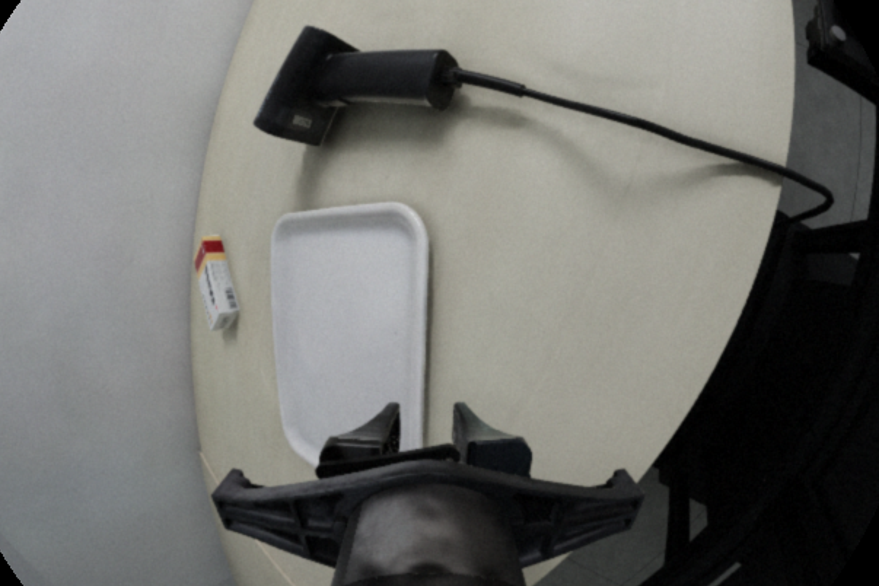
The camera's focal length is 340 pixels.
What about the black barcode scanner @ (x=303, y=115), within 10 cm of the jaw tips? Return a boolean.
False
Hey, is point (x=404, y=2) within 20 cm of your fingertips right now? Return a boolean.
False
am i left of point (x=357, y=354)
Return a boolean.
False
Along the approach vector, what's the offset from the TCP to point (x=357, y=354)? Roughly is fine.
Roughly 9 cm.
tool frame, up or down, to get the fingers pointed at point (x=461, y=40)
Up.
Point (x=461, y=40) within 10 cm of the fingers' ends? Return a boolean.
False
